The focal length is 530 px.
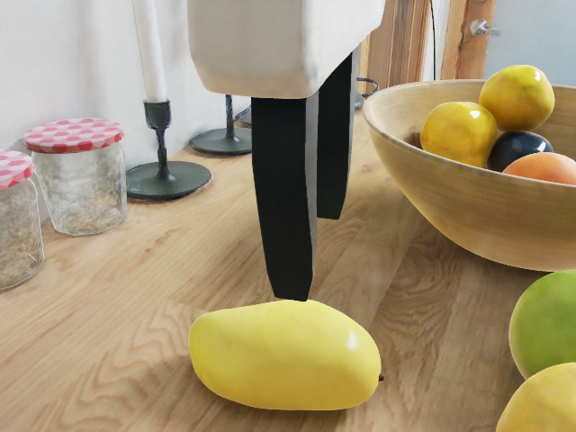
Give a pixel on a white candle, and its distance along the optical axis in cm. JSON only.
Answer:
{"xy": [147, 45], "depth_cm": 55.0}

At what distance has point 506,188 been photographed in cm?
33.8

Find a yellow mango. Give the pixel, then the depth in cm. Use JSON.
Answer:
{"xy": [223, 353], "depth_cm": 30.1}

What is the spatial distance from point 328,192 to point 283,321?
3.11 inches

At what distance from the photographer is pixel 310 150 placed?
19.6 cm

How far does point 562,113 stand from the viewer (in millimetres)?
569

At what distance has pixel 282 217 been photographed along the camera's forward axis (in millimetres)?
206

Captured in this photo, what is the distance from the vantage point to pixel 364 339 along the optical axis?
300 mm

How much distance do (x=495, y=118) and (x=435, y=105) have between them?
0.070 m

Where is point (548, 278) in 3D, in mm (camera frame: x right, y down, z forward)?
(151, 36, 305)

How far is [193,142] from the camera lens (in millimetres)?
745

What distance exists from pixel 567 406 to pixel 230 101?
60.0 cm

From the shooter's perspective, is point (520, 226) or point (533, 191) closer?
point (533, 191)

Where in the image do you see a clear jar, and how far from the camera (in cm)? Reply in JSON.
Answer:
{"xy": [85, 184], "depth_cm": 47.9}

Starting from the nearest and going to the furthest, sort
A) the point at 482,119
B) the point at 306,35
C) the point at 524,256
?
the point at 306,35 < the point at 524,256 < the point at 482,119

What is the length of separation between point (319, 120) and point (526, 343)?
0.555 feet

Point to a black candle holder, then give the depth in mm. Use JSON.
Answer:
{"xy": [237, 140], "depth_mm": 745}

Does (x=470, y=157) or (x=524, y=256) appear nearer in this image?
(x=524, y=256)

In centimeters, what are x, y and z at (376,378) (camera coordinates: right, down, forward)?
(5.0, 9.1, 29.6)

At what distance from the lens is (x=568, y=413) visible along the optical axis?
8.42 inches

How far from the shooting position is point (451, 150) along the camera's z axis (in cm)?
50.7
